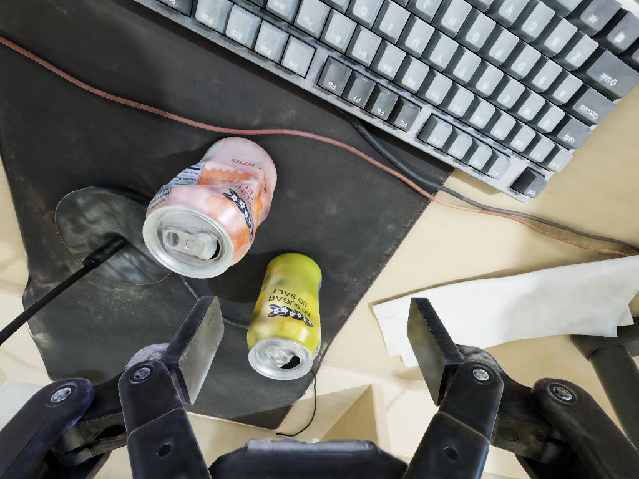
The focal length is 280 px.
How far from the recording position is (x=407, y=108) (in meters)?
0.20

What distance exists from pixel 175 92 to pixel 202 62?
35 mm

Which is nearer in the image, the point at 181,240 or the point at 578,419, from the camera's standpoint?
the point at 578,419

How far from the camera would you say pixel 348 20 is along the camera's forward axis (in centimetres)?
17.3

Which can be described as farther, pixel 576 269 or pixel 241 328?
pixel 241 328

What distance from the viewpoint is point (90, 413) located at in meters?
0.07

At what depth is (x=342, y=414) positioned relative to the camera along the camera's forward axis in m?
0.50

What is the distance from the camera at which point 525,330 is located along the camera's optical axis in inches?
13.70

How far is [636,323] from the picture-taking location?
34.5 centimetres

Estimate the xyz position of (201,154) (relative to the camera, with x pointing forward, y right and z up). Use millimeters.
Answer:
(257, -109, 79)

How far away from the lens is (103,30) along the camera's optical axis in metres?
0.21

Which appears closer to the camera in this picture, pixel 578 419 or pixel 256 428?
pixel 578 419

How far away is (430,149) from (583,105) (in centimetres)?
10.4

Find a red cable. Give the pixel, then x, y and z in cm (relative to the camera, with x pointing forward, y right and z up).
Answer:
[417,188], at (25.7, 9.1, 4.7)

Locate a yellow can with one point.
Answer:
(284, 330)

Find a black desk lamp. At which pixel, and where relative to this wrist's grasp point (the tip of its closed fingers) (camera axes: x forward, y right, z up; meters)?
(103, 214), offset (0.136, -0.213, 0.052)

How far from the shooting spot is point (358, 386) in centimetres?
44.4

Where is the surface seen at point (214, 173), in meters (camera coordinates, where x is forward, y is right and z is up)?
(0.197, -0.075, 0.047)

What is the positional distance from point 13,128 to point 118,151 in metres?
0.09

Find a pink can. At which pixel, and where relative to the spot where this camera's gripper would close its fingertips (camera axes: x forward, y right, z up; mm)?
(204, 209), offset (19, -63, 45)

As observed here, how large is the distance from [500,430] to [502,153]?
0.21 metres
